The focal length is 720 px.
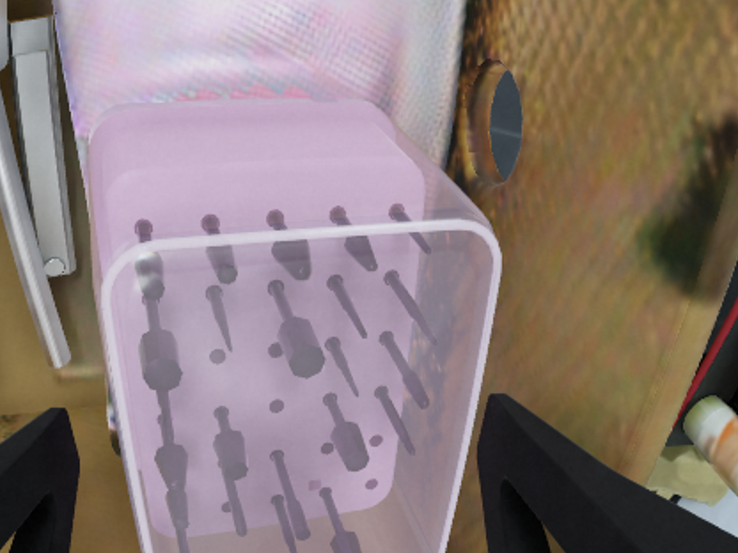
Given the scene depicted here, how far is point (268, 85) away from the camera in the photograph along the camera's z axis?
126 millimetres

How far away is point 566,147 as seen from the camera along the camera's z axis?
0.356 ft

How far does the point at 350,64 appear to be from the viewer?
12.8 cm

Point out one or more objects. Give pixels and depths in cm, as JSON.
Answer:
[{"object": "nail clipper", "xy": [27, 89], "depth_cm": 13.5}]

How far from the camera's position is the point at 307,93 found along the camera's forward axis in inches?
5.07

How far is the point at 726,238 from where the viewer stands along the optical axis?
0.267 ft

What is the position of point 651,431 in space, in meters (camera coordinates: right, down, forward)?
(0.040, 0.021, 0.095)

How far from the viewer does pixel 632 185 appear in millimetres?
95

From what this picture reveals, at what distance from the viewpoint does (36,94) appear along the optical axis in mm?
137

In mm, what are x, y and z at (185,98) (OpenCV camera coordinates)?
(-32, -32, 122)

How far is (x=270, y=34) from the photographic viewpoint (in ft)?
0.393
